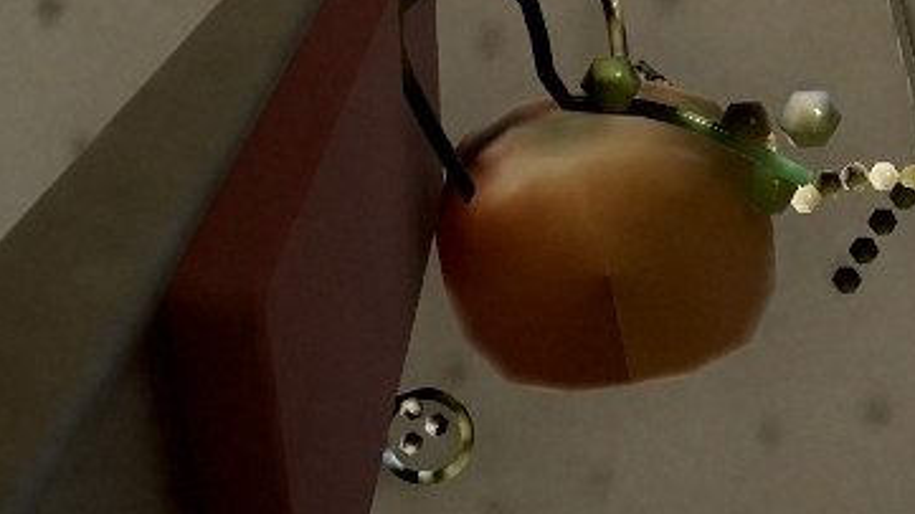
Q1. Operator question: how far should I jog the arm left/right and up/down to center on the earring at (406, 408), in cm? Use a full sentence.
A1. In the wrist camera view, aligning the jaws with the earring at (406, 408) takes a move of 2.5 centimetres left and 4.3 centimetres down.

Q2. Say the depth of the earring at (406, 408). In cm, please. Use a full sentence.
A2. The camera sees the earring at (406, 408) at a depth of 11.5 centimetres.

